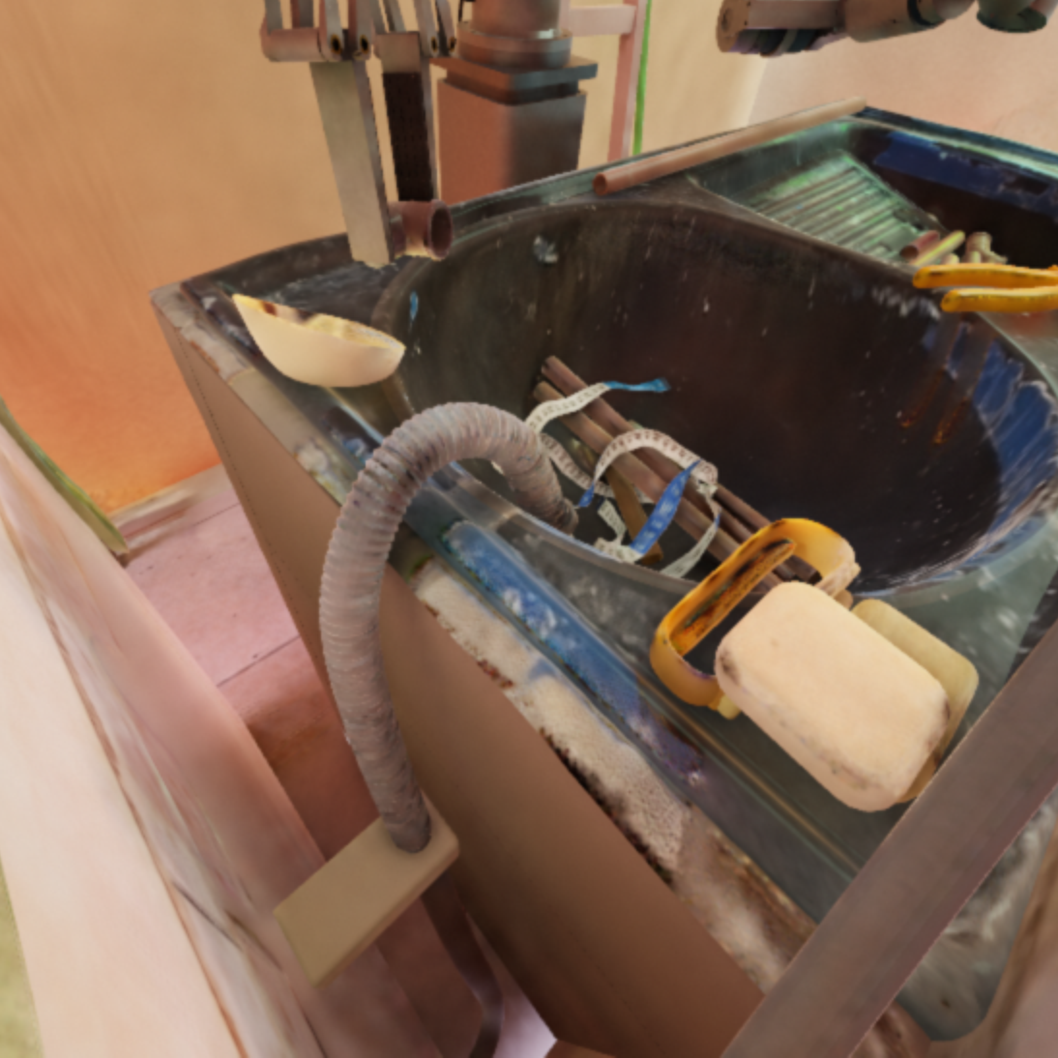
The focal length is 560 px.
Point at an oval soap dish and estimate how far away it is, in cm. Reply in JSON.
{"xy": [325, 364], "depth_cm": 28.9}
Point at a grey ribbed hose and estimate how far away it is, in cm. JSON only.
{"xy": [374, 755], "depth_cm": 27.8}
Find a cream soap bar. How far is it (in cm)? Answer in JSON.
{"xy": [850, 683], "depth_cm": 18.0}
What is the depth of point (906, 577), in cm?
37.7
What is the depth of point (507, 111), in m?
0.63
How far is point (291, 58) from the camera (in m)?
0.21
